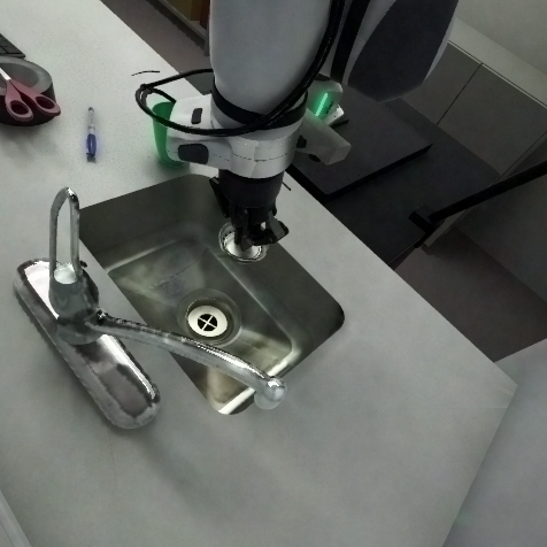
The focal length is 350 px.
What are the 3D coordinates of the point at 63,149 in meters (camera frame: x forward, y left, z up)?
(0.569, 0.342, 0.197)

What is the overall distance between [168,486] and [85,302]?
0.669 feet

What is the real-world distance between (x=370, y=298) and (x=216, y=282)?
296 millimetres

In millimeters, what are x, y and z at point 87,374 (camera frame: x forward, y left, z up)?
(357, 202, -110)

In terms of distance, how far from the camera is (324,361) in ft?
1.575

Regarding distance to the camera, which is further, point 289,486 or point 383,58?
point 289,486

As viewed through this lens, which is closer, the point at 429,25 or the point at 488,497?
the point at 429,25

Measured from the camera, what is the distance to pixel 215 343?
0.625m

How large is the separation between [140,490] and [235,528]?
0.102 meters

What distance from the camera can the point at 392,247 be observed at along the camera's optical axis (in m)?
0.811

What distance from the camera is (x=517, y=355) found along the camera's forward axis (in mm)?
663

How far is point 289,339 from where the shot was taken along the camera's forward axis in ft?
2.081

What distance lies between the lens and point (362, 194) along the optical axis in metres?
0.901

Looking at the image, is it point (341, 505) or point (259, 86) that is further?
point (341, 505)

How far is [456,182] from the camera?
109.5 centimetres

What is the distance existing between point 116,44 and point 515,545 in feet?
3.546

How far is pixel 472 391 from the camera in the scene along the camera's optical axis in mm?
531
